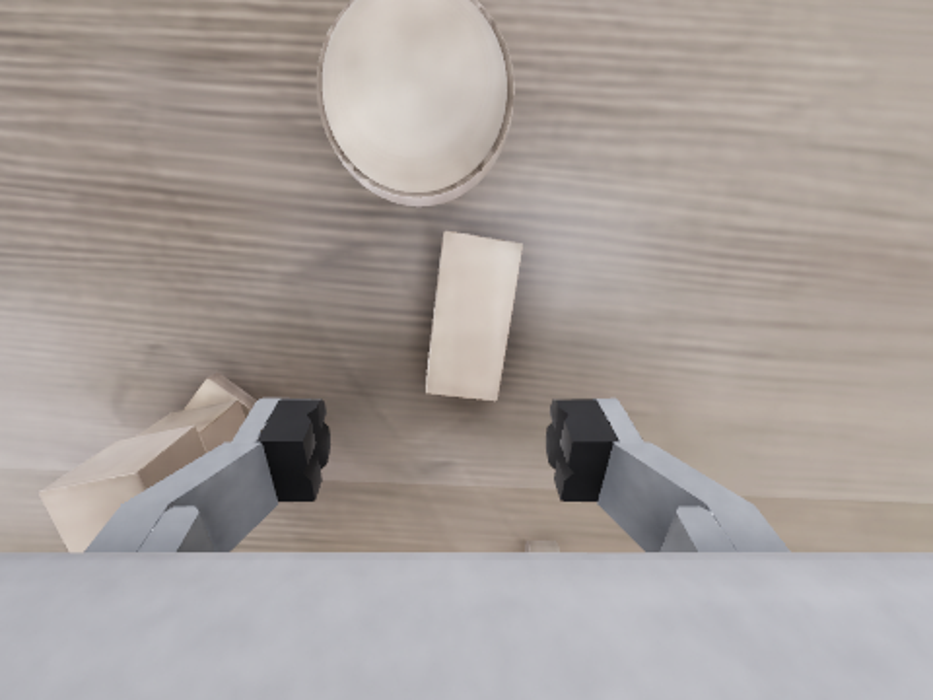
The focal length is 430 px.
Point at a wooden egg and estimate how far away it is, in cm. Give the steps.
Location: (399, 127)
Opposite edges: (322, 96), (507, 96)
Size in pixels = 507 - 322 = 185 px
Actual size ≈ 4.0 cm
Depth = focal length × actual size / size in pixels = 430 × 4.0 / 185 = 9.3 cm
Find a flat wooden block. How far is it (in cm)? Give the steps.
Location: (471, 290)
Opposite edges: (458, 396), (483, 237)
Size in pixels = √((483 - 458)² + (396 - 237)²) = 161 px
Actual size ≈ 6.1 cm
Depth = focal length × actual size / size in pixels = 430 × 6.1 / 161 = 16.3 cm
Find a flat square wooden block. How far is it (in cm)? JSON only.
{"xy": [214, 395], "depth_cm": 17.6}
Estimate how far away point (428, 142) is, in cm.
8.9
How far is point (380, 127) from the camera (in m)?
0.09
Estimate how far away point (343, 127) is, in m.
0.09
